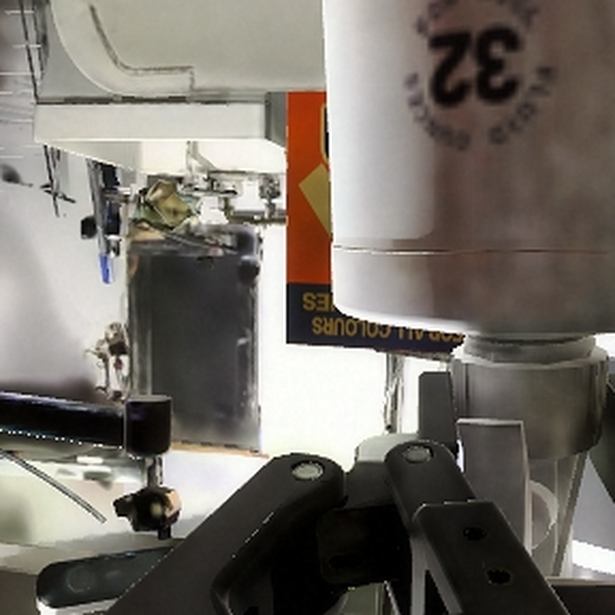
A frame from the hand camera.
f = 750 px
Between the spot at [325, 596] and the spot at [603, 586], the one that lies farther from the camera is the spot at [325, 596].
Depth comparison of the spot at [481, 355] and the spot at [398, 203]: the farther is the spot at [481, 355].
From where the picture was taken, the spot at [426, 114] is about 0.119 metres away.
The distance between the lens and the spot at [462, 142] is 0.116 metres.
